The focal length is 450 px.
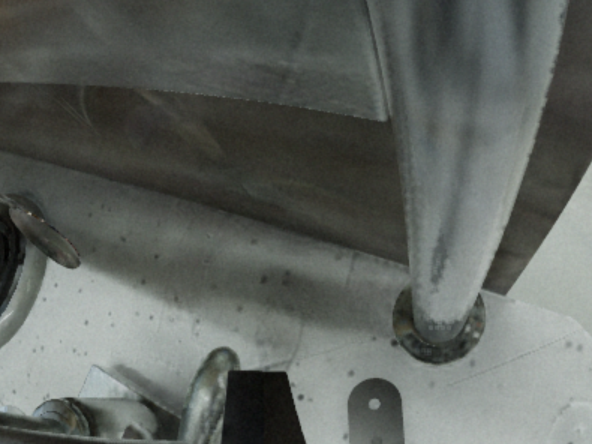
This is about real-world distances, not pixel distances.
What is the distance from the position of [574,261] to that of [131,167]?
0.77 meters

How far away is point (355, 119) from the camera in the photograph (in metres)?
0.12

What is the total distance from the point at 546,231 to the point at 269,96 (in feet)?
0.33

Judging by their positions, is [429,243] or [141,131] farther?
[141,131]

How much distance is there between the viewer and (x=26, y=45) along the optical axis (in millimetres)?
95

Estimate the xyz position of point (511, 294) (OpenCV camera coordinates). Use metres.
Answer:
(0.381, 0.121, 0.721)

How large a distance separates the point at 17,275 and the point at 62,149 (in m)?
0.10

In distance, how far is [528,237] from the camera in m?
0.14

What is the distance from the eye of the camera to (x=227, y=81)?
83 mm

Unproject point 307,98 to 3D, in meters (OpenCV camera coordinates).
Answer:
(0.002, -0.022, 0.079)

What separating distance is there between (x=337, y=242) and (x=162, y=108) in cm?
10.9

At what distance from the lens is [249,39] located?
0.07m

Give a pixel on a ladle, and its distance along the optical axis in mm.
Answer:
(36,227), 176 mm

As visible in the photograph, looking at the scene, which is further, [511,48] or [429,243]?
[429,243]

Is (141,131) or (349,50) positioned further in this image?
(141,131)

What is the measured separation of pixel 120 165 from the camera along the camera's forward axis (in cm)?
25.4

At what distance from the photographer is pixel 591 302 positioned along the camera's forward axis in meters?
0.67

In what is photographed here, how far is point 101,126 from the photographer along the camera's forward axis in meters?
0.20
